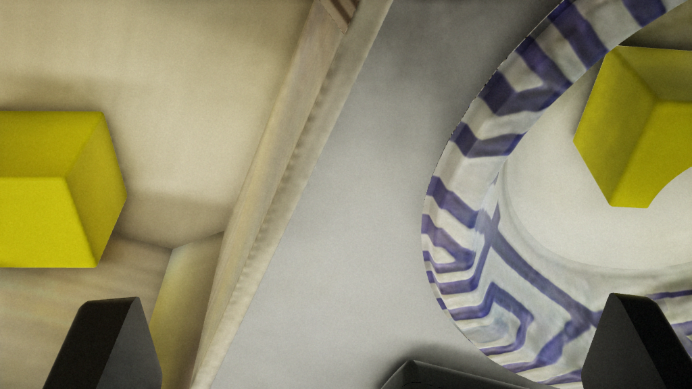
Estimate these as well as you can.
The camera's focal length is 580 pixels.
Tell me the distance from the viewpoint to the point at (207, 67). About 14.9 cm.
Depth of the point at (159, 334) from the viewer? About 16.1 cm.
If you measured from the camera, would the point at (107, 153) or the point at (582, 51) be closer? The point at (582, 51).
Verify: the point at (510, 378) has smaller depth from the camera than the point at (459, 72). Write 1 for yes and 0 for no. 0
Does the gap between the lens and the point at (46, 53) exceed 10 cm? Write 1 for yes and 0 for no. 1
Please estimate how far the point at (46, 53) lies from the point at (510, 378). About 20.9 cm.
